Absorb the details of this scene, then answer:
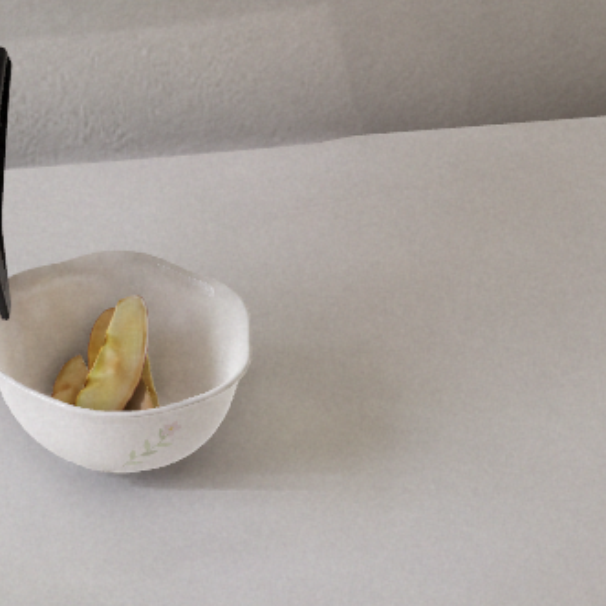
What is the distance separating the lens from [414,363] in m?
1.37

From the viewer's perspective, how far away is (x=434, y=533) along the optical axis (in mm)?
1263

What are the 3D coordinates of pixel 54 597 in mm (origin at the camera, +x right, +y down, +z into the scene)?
(-104, 123, 1207)

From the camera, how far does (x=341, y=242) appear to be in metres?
1.45

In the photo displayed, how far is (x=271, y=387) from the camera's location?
1341mm

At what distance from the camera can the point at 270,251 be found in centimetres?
143.4

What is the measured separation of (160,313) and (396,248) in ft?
0.56

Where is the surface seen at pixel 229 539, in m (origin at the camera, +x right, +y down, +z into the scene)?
(-0.031, 0.102, 1.248)

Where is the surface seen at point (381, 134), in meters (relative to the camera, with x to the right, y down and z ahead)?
(0.041, -0.089, 1.535)

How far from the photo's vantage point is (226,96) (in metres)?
1.50

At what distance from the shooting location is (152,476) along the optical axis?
1279mm

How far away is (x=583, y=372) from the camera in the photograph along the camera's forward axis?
4.499ft

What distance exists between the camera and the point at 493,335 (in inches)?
54.72
